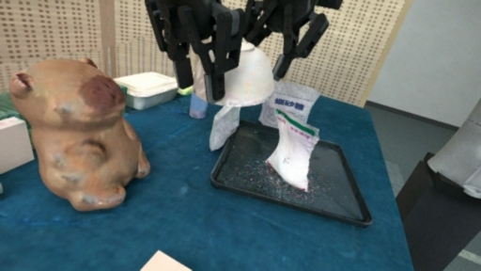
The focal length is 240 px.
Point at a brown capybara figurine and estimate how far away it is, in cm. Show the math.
Position in the image: (91, 104)
Opposite edges: (53, 59), (110, 207)
Span in the image = sqrt((110 - 53)^2 + (207 - 59)^2) = 159 px
Actual span ≈ 19.6 cm
Distance from the camera = focal length * actual span / span in the image = 240 * 19.6 / 159 = 29.6 cm
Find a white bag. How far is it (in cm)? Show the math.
Position in the image: (230, 123)
Opposite edges: (212, 126), (234, 131)
Span in the image = sqrt((234 - 212)^2 + (131 - 126)^2) = 23 px
Actual span ≈ 5.0 cm
Distance from the camera = focal length * actual span / span in the image = 240 * 5.0 / 23 = 52.2 cm
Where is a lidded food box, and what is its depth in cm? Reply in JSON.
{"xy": [160, 98], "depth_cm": 66.5}
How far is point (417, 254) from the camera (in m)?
0.67
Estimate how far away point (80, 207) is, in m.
0.31
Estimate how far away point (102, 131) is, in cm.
31.7
